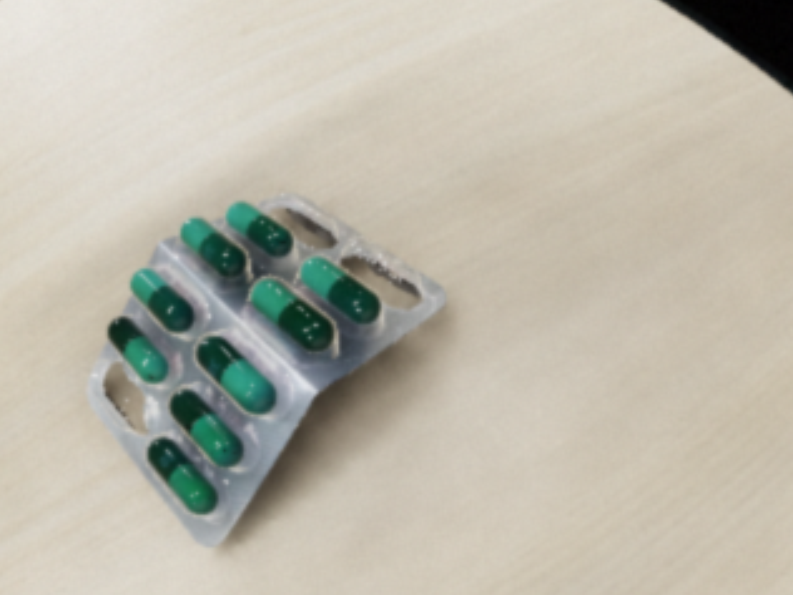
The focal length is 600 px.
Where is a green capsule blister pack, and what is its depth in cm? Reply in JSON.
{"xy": [272, 327], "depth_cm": 11.1}
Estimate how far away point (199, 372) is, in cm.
11.9
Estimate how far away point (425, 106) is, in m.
0.16
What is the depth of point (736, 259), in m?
0.12
